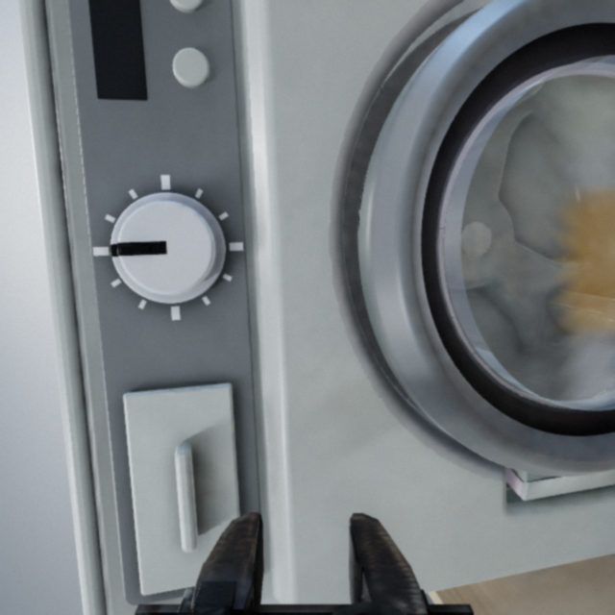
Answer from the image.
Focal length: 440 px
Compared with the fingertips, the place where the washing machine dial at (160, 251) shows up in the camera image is higher.
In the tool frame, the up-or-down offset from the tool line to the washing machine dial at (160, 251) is 4.4 inches up.
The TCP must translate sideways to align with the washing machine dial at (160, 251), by 2.4 inches left.
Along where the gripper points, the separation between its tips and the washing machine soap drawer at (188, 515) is 1.1 inches.
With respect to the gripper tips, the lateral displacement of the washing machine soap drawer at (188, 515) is 2.1 inches left.
